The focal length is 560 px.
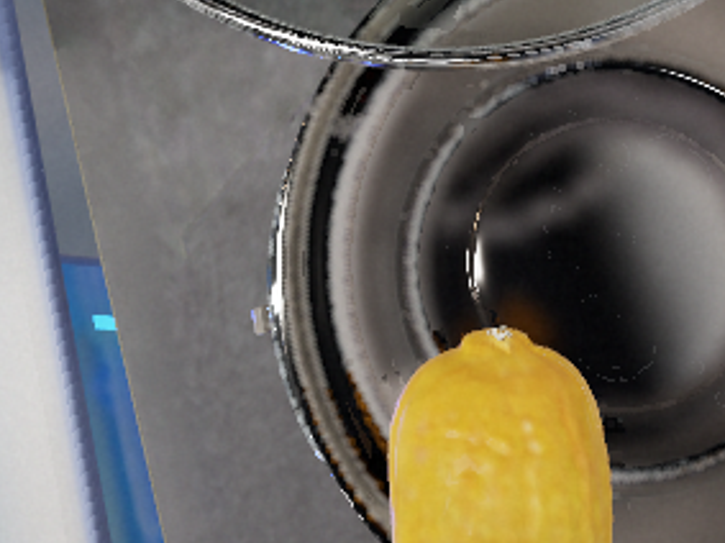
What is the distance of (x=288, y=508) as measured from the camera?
1.028 feet

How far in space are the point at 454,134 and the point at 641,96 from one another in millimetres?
90

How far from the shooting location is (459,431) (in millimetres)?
93

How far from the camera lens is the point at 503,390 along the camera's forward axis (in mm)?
95

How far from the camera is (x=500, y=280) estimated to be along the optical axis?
0.242 metres

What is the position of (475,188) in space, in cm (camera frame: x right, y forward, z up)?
(5.4, 24.9, 3.9)

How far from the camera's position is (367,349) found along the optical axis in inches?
7.29

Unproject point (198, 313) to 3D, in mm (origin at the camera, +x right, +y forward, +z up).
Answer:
(-78, 330, -18)

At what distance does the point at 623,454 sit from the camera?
229 millimetres

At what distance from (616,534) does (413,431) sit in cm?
13.5

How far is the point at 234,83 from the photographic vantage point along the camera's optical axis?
0.331m

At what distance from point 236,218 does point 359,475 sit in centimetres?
18.8

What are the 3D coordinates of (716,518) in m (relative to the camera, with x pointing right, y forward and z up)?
(0.126, 0.186, -0.087)

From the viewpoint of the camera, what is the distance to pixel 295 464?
0.313 meters

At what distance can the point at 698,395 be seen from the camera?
0.222 meters
